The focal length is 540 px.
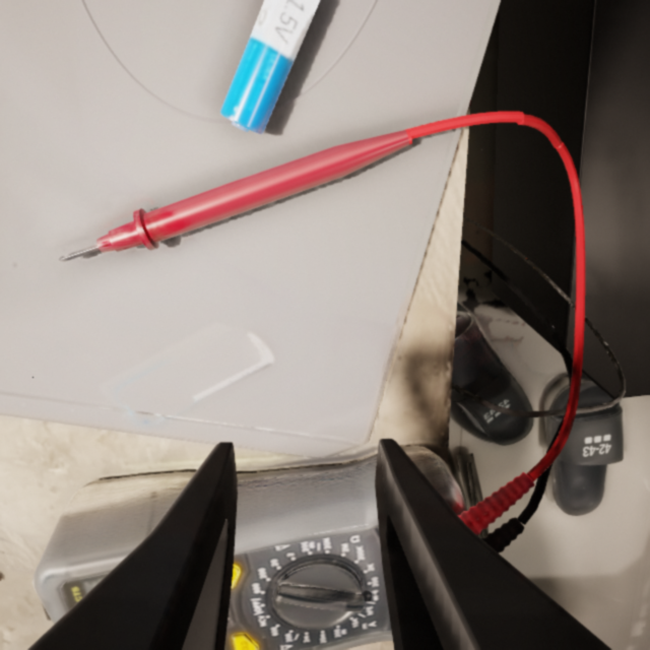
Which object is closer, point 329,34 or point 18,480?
point 329,34

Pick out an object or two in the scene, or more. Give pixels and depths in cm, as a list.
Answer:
- red test probe (232, 197): 16.4 cm
- blue white aa battery (293, 24): 14.6 cm

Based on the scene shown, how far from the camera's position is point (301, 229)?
18.2 centimetres

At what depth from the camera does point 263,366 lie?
0.200 meters

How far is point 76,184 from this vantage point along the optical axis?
0.561ft

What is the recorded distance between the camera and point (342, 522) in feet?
0.609

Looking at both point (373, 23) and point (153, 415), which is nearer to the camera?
point (373, 23)

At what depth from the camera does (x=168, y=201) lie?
6.89 inches

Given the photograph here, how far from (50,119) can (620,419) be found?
0.885 m

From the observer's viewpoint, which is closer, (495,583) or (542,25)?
(495,583)

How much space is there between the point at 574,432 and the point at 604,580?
1.344 feet

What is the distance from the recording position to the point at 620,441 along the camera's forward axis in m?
0.835

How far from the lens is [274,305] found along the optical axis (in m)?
0.191

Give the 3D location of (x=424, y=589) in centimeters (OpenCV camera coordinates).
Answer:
(1.4, 3.8, 7.6)

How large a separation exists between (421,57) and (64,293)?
13.9 centimetres

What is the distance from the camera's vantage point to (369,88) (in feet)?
0.546

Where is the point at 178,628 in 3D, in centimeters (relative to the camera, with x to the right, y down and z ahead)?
(-1.8, 3.7, 6.6)

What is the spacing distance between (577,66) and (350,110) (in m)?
0.405
